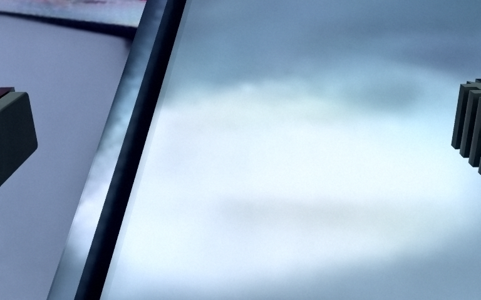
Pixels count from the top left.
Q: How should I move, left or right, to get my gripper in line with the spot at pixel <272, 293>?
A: Should be right.
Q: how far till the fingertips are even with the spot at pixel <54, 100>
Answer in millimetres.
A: It's 219mm.
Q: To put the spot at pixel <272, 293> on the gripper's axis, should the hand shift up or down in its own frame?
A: You'd move down.
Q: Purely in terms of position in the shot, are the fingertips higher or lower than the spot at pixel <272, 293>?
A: The fingertips are higher in the shot.
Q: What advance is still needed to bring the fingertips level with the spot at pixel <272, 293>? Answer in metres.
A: 0.056m more.
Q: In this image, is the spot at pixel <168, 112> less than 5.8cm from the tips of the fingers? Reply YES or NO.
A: NO
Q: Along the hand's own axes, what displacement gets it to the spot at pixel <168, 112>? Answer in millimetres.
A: Move 31mm left, 35mm down and 106mm forward.
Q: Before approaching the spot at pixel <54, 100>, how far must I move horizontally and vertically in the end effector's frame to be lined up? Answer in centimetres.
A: Move 12.1cm left and 6.5cm down.
